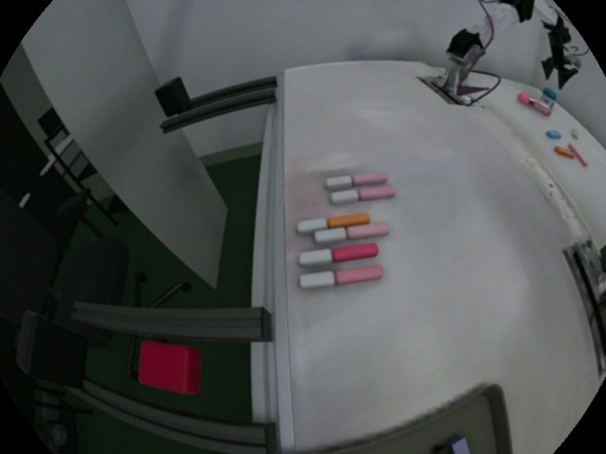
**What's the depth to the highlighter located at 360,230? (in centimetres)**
around 25 centimeters

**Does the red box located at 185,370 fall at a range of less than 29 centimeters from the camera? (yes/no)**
yes

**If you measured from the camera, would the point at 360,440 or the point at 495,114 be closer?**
the point at 360,440

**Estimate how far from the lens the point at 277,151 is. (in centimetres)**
around 39 centimeters

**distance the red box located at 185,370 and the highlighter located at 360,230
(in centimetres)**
around 23 centimeters

